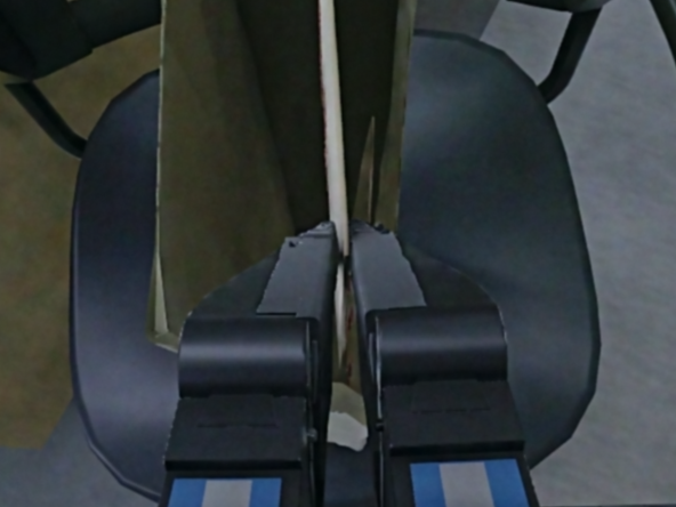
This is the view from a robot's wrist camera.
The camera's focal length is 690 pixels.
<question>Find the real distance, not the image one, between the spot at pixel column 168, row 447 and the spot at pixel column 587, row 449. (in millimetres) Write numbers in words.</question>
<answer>One thousand one hundred seventy-four millimetres</answer>
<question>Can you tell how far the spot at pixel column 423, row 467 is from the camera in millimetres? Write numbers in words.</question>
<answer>Eighty-four millimetres</answer>
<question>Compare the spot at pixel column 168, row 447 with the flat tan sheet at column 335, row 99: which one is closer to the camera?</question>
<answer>The spot at pixel column 168, row 447</answer>
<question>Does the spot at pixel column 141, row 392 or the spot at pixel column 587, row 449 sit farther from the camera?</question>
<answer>The spot at pixel column 587, row 449</answer>
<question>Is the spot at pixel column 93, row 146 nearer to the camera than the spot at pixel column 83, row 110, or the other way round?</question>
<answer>The spot at pixel column 93, row 146</answer>
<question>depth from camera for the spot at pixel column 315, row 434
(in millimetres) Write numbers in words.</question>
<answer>Ninety-two millimetres</answer>
